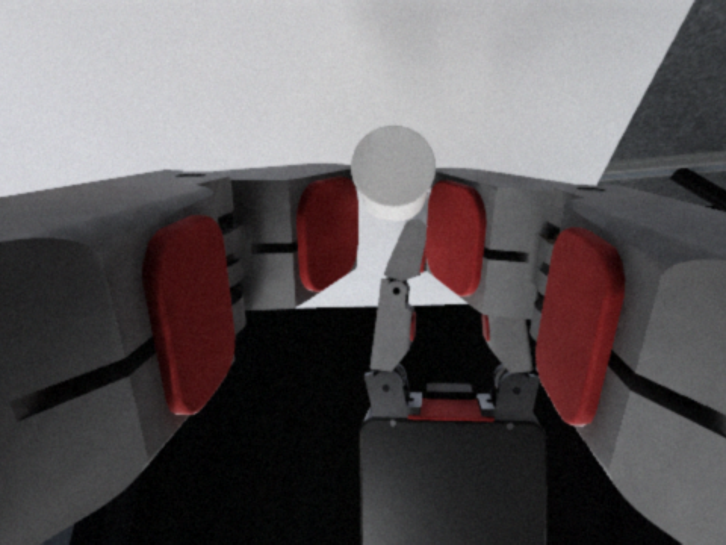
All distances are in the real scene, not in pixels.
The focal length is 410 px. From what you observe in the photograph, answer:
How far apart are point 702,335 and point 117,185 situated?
93mm

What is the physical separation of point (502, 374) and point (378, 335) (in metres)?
0.103

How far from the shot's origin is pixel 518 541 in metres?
0.302

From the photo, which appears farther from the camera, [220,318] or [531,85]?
[531,85]

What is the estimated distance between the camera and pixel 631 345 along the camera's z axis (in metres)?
0.051

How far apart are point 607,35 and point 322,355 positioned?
1614 millimetres

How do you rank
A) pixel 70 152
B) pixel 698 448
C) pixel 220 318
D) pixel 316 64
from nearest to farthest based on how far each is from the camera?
pixel 698 448
pixel 220 318
pixel 316 64
pixel 70 152

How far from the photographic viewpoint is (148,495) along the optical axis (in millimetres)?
1545

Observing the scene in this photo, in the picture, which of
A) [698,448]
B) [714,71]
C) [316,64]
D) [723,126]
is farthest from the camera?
[723,126]

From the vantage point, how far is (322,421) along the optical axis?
160.3 centimetres

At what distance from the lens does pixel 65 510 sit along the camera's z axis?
0.179ft

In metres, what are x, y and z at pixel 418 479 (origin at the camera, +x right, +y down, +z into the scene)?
(0.044, 0.161, 0.315)

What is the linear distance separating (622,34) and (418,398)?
0.277 metres

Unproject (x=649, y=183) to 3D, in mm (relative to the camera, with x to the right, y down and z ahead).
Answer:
(1004, -309, 1340)

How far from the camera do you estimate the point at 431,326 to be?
64.81 inches

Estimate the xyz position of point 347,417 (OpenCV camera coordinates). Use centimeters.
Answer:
(-5.4, 56.2, 159.7)

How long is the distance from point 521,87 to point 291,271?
0.173 metres

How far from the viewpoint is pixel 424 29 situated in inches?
7.18

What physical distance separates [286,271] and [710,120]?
1407mm

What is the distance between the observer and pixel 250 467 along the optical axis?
5.307 ft

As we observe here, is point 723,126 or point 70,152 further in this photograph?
point 723,126

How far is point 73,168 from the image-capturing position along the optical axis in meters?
0.317

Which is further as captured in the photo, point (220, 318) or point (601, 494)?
point (601, 494)
